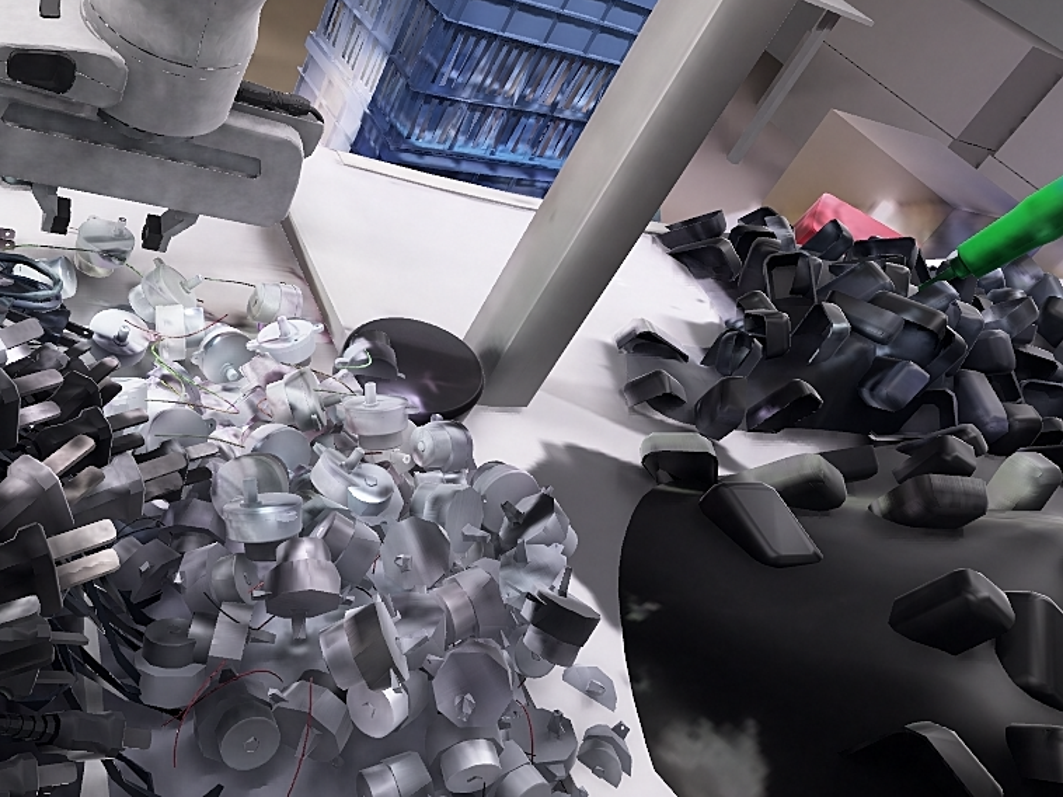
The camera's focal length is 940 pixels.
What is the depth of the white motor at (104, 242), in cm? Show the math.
True size ≈ 3.7 cm
Opposite edges: (101, 277), (107, 220)
Size in pixels = √((107 − 101)² + (277 − 220)²) = 57 px
Distance from the camera = focal length × true size / size in pixels = 940 × 3.7 / 57 = 61.0 cm
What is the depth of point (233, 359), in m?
0.564
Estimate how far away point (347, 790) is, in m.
0.385
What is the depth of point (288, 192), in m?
0.583
